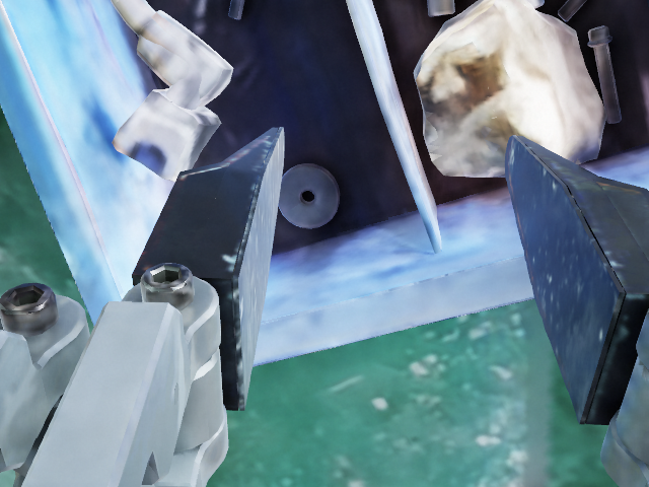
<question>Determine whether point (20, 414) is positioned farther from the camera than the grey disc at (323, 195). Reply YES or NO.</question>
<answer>NO.</answer>
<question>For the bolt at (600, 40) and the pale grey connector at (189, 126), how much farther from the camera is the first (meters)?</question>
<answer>0.056 meters.</answer>
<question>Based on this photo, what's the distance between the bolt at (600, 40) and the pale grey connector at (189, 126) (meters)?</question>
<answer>0.164 meters.</answer>
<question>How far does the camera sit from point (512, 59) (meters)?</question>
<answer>0.238 meters.</answer>
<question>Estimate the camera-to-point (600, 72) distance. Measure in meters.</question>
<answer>0.279 meters.</answer>
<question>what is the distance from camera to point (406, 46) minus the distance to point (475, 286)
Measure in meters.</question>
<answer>0.071 meters.</answer>
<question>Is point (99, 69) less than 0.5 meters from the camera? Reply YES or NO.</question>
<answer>YES.</answer>
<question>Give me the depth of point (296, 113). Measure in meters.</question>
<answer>0.305 meters.</answer>
